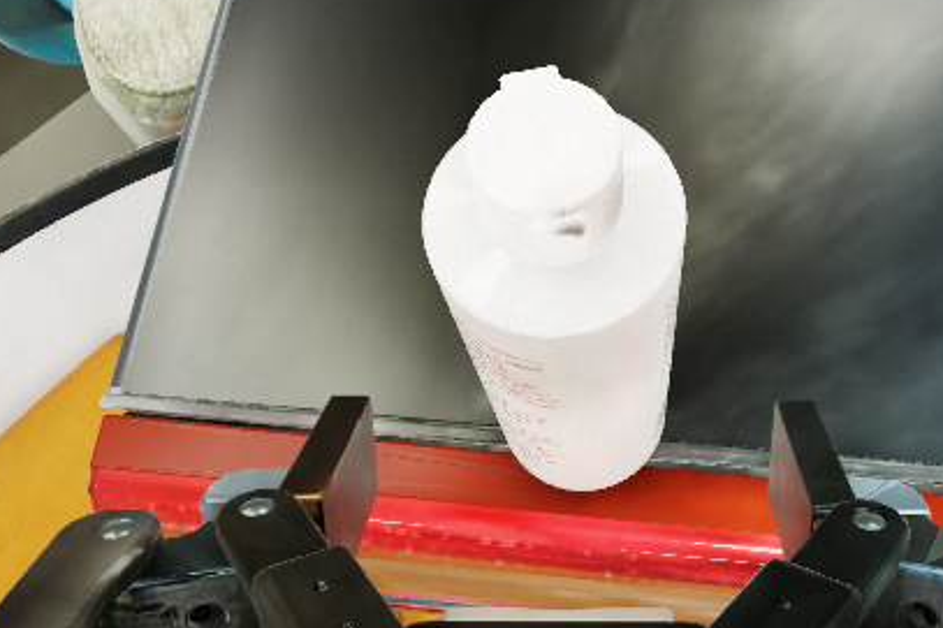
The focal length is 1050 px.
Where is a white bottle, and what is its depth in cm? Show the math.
Location: (538, 341)
Edges: (456, 322), (678, 292)
Span in the image = √((678 − 456)² + (322 − 292)²) = 224 px
Physical span ≈ 4.4 cm
Depth = focal length × physical span ÷ span in the image = 1050 × 4.4 ÷ 224 = 20.6 cm
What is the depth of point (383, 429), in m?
0.323
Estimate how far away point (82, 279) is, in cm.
81.6
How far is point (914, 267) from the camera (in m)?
0.342
